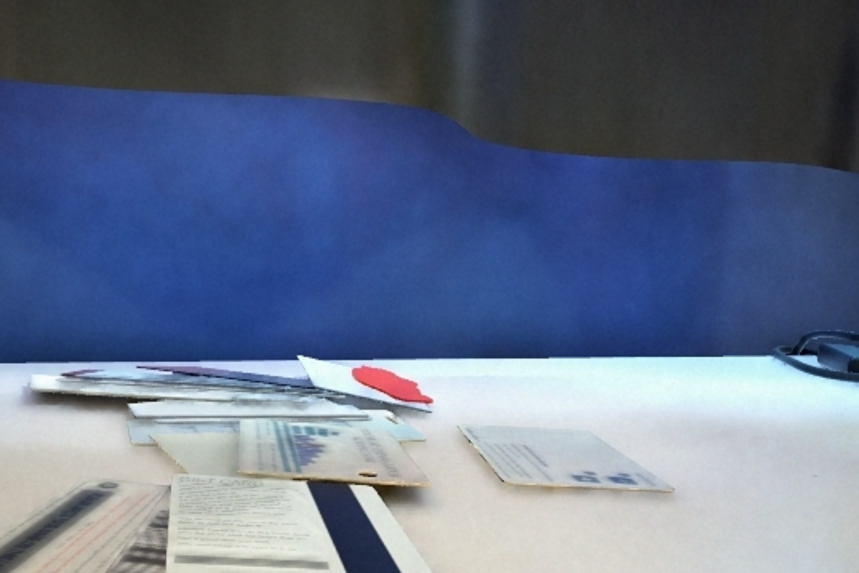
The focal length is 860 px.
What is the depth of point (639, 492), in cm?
27.3
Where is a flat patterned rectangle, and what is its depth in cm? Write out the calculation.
Location: (325, 442)
Edge pixels: (238, 446), (412, 459)
Size in the image = √((412 − 238)² + (459 − 446)²) = 174 px
Actual size ≈ 5.6 cm
Depth = focal length × actual size / size in the image = 860 × 5.6 / 174 = 27.7 cm
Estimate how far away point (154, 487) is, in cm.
23.3
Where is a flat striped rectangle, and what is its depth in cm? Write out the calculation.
Location: (299, 556)
Edge pixels: (168, 543), (418, 552)
Size in the image = √((418 − 168)² + (552 − 543)²) = 250 px
Actual size ≈ 5.5 cm
Depth = focal length × actual size / size in the image = 860 × 5.5 / 250 = 18.9 cm
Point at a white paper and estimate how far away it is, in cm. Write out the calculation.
Location: (322, 410)
Edge pixels: (129, 409), (356, 409)
Size in the image = 356 − 129 = 227 px
Actual size ≈ 8.9 cm
Depth = focal length × actual size / size in the image = 860 × 8.9 / 227 = 33.7 cm
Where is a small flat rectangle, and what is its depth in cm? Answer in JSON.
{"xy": [511, 458], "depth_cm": 29.8}
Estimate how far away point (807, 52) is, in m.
0.512
